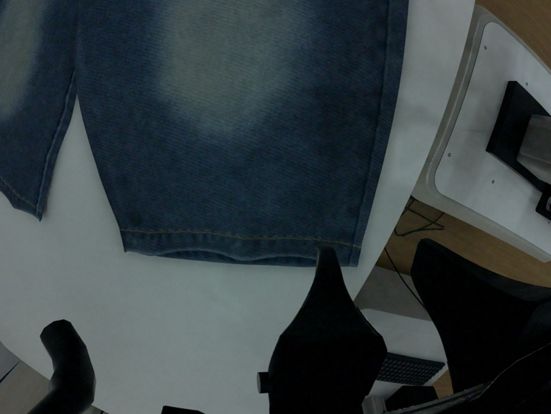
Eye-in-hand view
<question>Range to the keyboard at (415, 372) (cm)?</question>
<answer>The picture puts the keyboard at (415, 372) at a depth of 70.2 centimetres.</answer>
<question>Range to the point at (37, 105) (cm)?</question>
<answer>The picture puts the point at (37, 105) at a depth of 15.5 centimetres.</answer>
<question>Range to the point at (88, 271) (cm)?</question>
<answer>The picture puts the point at (88, 271) at a depth of 21.8 centimetres.</answer>
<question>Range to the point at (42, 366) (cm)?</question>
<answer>The picture puts the point at (42, 366) at a depth of 32.9 centimetres.</answer>
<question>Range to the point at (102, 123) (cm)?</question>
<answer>The picture puts the point at (102, 123) at a depth of 15.2 centimetres.</answer>
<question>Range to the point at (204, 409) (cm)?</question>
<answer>The picture puts the point at (204, 409) at a depth of 29.7 centimetres.</answer>
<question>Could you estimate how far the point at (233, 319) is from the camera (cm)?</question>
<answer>From the lens, the point at (233, 319) is about 22.4 centimetres away.</answer>
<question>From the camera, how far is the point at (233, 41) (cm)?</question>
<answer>The point at (233, 41) sits 14.2 centimetres from the camera.</answer>
